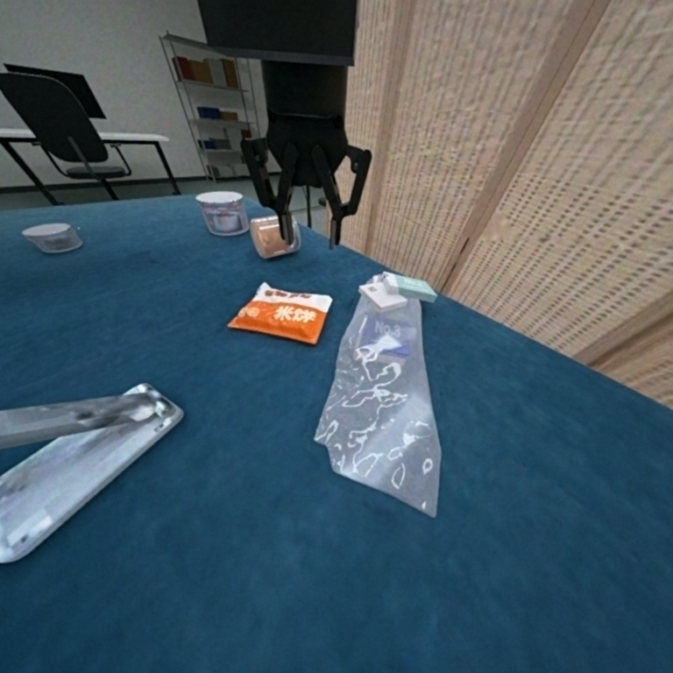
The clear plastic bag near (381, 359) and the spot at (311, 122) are 24 centimeters apart.
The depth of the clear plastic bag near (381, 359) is 22 centimeters.
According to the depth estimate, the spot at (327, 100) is 16 centimeters from the camera.
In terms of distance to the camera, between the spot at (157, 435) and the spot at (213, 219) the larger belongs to the spot at (213, 219).
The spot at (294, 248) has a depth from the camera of 41 centimeters.
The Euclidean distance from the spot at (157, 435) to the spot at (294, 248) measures 37 centimeters.
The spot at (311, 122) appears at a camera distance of 18 centimeters.
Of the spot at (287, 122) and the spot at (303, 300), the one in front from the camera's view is the spot at (287, 122).
